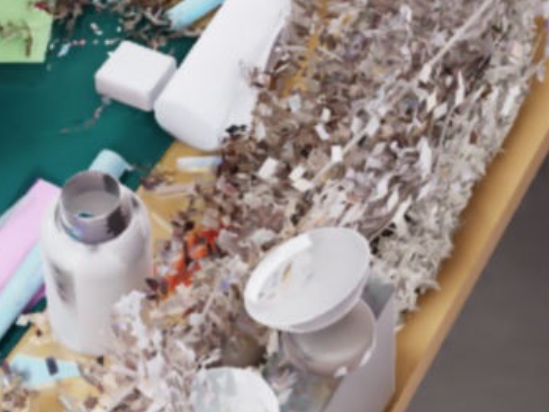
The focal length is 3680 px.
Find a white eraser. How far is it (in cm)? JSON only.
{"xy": [127, 77], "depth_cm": 262.2}
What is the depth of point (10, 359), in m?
2.523
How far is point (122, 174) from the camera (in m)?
2.603
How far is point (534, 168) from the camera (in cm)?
261.1
